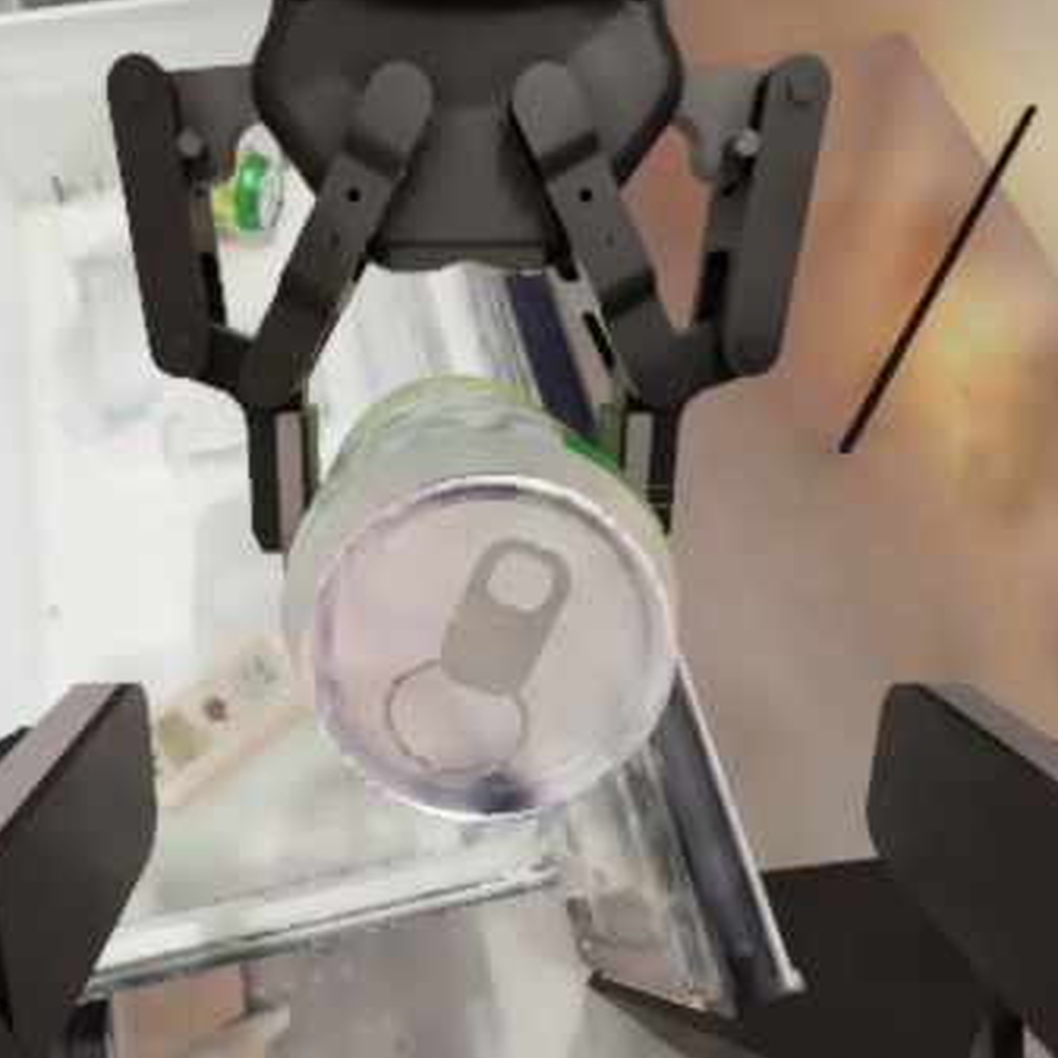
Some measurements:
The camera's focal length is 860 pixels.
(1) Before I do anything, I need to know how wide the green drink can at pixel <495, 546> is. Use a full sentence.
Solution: To grasp the green drink can at pixel <495, 546>, the gripper must open about 2.4 in.
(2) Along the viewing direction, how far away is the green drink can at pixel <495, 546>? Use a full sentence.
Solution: From the viewpoint of this photo, the green drink can at pixel <495, 546> is 4.8 in away.
